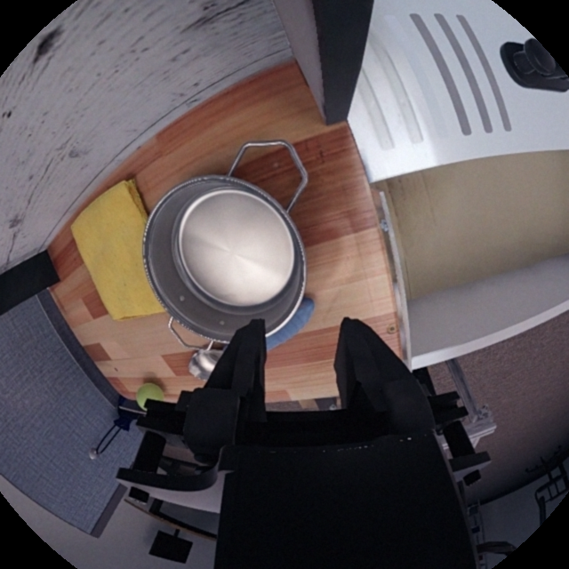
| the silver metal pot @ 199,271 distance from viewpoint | 16 centimeters |
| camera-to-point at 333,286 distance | 15 centimeters |
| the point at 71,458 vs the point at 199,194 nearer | the point at 199,194 |
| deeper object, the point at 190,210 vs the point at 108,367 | the point at 108,367 |
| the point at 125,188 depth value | 13 centimeters |
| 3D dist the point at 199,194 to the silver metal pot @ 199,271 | 5 centimeters |
